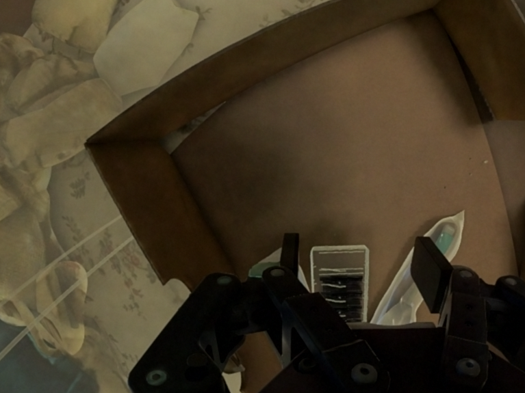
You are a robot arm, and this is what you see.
If I wanted my jaws lined up with point (141, 128), how far would I slide sideways (millimeters)?
left 130 mm
Along the approach direction, how far must the gripper still advance to reach point (141, 128) (millimeters)?
54 mm
left shift needed to align gripper with point (274, 77)? (Y/N)
Y
Along the approach vector, what's the offset from the TCP to point (274, 77) (millimeters)?
116 mm
Work out whether, in its camera frame, the gripper shifts up or down to point straight at point (274, 77).
up
